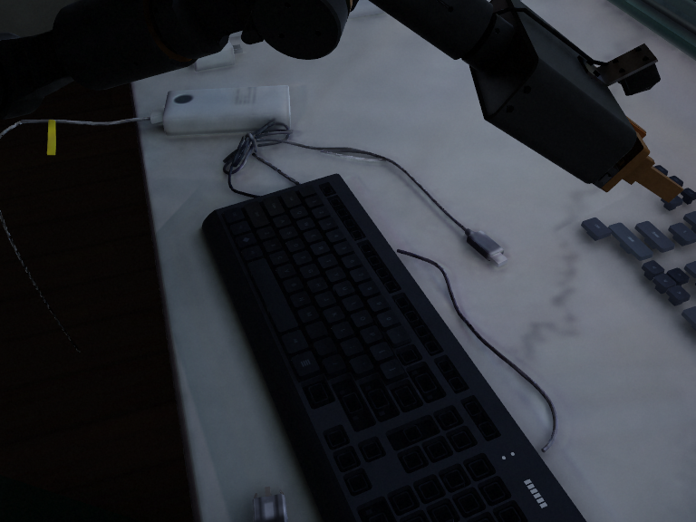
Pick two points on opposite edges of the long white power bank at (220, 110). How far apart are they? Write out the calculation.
Actual size ~ 14.7 cm
Opposite edges: (163, 114), (289, 107)
Apparent size = sqrt((289 - 163)**2 + (114 - 107)**2) = 126 px
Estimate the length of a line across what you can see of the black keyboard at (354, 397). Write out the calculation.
Actual size ~ 15.6 cm
Opposite edges: (291, 443), (450, 330)
Apparent size = sqrt((450 - 291)**2 + (443 - 330)**2) = 195 px
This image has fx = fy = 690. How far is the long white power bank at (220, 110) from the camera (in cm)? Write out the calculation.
Depth = focal length * actual size / apparent size = 690 * 14.7 / 126 = 80.5 cm
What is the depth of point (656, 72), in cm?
46.5
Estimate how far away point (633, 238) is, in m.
0.651
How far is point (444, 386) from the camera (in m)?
0.521
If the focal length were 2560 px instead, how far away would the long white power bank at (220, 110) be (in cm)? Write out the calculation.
Depth = focal length * actual size / apparent size = 2560 * 14.7 / 126 = 298.7 cm
